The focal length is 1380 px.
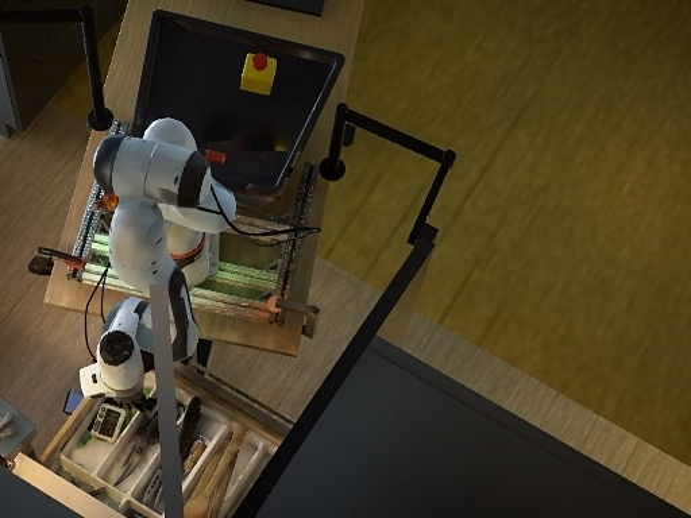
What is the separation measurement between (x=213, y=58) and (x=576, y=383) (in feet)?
5.215

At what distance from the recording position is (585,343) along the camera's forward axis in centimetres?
422.0

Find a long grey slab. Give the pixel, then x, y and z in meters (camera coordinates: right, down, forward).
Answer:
(162, 356), at (-0.190, 0.101, 1.435)

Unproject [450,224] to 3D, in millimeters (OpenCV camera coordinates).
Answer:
(330, -108, 4362)

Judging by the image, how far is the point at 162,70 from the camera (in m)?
3.237

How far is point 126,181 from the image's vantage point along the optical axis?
8.246ft

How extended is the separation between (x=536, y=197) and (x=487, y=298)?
404 millimetres

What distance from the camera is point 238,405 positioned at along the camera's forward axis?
3.124 m

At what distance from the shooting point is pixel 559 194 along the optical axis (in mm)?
4446

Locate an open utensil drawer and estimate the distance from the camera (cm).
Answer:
(270,428), 312.4 cm

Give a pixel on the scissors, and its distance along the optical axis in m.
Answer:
(142, 444), 3.159 m

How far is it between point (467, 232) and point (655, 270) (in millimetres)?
602

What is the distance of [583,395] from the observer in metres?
4.142

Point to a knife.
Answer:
[185, 429]

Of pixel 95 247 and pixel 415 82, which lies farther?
pixel 415 82

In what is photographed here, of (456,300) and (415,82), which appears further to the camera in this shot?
(415,82)

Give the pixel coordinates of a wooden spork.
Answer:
(195, 510)

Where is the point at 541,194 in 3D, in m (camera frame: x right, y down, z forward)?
(0.630, -0.206, 4.440)

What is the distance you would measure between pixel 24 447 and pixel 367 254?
1546 millimetres

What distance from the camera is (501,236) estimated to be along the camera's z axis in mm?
4359

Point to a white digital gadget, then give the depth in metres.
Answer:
(105, 433), 3.160 metres

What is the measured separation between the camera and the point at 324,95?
3.220m

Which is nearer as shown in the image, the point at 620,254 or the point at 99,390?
the point at 99,390
